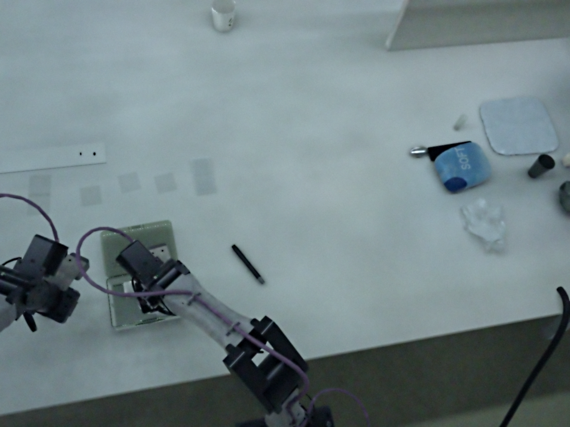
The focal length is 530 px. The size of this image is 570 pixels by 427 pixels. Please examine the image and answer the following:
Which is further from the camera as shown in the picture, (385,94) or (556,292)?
(385,94)

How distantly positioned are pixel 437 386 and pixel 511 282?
77.2cm

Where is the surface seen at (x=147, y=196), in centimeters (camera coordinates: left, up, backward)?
(34.9, 4.2, -135.1)

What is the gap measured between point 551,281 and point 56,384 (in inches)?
48.46

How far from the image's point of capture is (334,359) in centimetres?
198.6

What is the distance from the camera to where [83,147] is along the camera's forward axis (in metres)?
1.39

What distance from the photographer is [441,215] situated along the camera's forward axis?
1436 millimetres

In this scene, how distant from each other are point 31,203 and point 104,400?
1104mm

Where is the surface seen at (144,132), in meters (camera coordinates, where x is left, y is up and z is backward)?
(0.378, 0.218, -1.429)

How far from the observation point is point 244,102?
151.1cm

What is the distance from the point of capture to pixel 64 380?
1.15 metres

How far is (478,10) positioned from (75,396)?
1488mm

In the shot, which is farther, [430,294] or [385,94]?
[385,94]

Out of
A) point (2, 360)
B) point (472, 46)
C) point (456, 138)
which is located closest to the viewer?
point (2, 360)

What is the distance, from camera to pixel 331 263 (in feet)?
4.39

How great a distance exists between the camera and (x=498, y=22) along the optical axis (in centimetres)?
164.3

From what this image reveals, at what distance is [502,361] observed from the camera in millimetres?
2065
